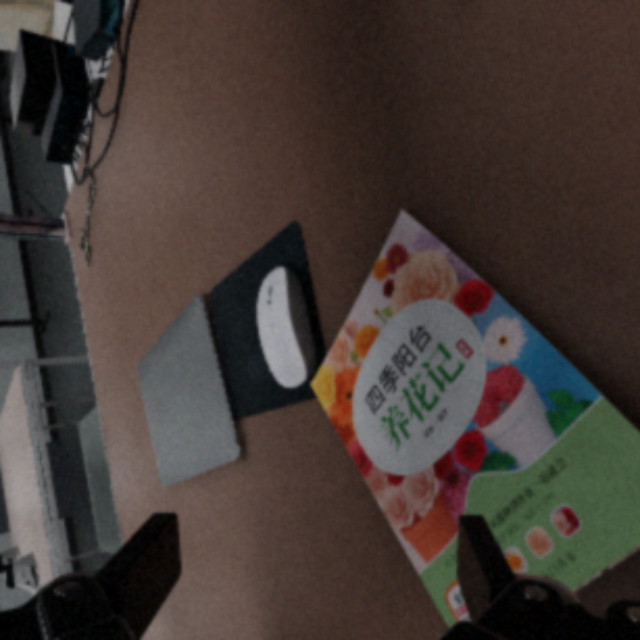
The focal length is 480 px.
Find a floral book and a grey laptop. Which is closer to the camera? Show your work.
Floral book: at (490, 447), depth: about 28.6 cm
Grey laptop: at (192, 405), depth: about 64.2 cm
Compare the depths: 28.6 < 64.2
Closer to the camera: floral book
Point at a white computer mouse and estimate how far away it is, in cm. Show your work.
Position in the image: (290, 340)
Edges: (272, 271), (296, 386)
Apparent size = sqrt((296 - 272)^2 + (386 - 271)^2) = 117 px
True size: about 11.0 cm
Distance from the camera = focal length * true size / apparent size = 480 * 11.0 / 117 = 45.1 cm
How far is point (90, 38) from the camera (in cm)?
77.8
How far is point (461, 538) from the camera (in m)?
0.14
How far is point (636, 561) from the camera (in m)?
0.25
